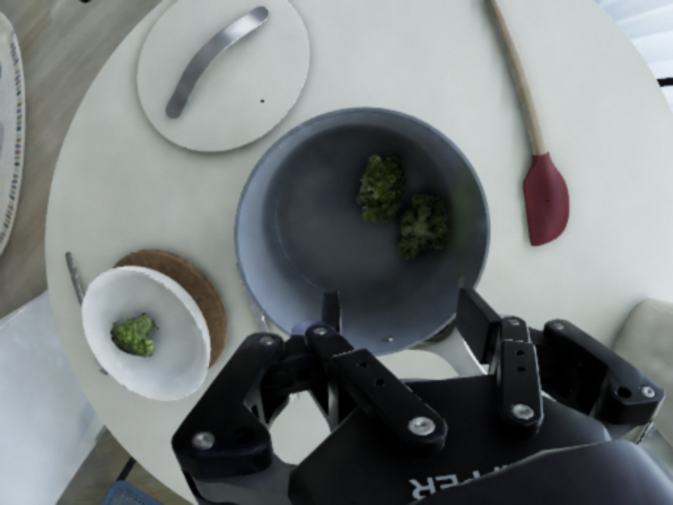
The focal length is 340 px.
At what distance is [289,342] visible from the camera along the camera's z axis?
12.0cm

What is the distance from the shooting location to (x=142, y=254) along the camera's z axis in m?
0.370

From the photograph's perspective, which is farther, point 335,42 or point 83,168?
point 83,168

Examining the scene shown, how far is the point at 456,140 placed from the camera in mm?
345

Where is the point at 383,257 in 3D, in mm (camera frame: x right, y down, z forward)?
(50, 5, 365)

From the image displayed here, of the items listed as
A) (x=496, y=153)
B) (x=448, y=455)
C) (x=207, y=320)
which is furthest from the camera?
(x=207, y=320)

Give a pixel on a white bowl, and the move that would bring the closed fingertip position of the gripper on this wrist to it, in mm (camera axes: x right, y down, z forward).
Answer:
(157, 375), offset (-270, 138, 223)

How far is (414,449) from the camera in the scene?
0.062 m

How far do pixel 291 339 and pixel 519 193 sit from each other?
349mm

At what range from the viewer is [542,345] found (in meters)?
0.110

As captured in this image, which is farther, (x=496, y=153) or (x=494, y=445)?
(x=496, y=153)

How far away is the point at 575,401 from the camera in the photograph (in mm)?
95

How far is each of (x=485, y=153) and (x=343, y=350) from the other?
327 millimetres

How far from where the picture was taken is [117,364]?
0.373 m

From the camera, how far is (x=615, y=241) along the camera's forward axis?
377 millimetres

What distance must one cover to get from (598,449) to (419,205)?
31.0cm

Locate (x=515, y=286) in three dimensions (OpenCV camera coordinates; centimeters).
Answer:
(22.9, 4.3, 39.4)

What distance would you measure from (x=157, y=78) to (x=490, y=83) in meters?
0.375

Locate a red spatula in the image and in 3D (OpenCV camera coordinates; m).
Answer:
(542,180), at (0.241, -0.084, 0.345)

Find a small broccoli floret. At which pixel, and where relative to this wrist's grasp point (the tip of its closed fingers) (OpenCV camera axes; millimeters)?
(130, 332), offset (-270, 67, 173)
